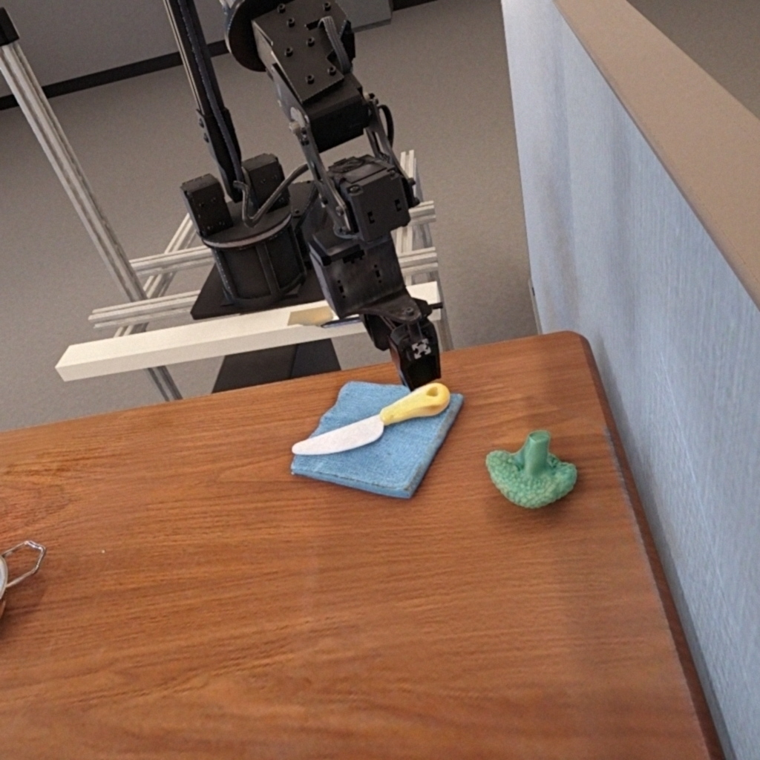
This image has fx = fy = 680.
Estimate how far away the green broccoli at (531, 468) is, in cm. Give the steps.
Physical size ≈ 3.7 cm
Edge pixels: (521, 448), (548, 503)
Size in pixels = sqrt((548 - 521)^2 + (503 - 448)^2) = 61 px
Distance from the camera = focal length * physical size / size in pixels = 680 * 3.7 / 61 = 41.2 cm
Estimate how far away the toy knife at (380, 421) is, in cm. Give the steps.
Physical size ≈ 11.4 cm
Edge pixels: (309, 454), (448, 391)
Size in pixels = sqrt((448 - 309)^2 + (454 - 391)^2) = 153 px
Distance from the camera = focal length * physical size / size in pixels = 680 * 11.4 / 153 = 50.7 cm
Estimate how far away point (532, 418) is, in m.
0.496
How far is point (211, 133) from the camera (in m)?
0.608
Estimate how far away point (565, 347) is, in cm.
55.2
